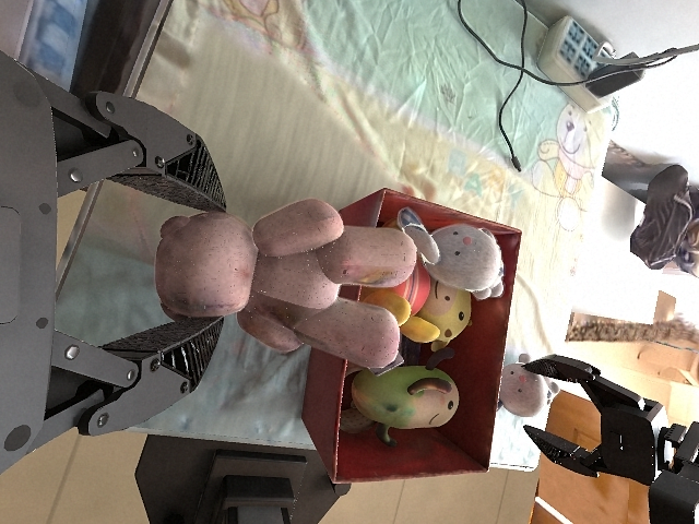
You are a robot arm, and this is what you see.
- camera depth of the dark charging cable at pixel [518, 166]: 52.3 centimeters
- measured depth of the pink plush bear at pixel [205, 270]: 15.8 centimeters
- distance from camera to the spot at pixel [330, 122]: 41.5 centimeters
- camera depth of the power cord at pixel [634, 61]: 44.3 centimeters
- the green plush toy at pixel [433, 401] observed depth: 34.9 centimeters
- the spot at pixel [428, 433] range from camera: 41.9 centimeters
- the spot at pixel [196, 501] camera distance: 78.6 centimeters
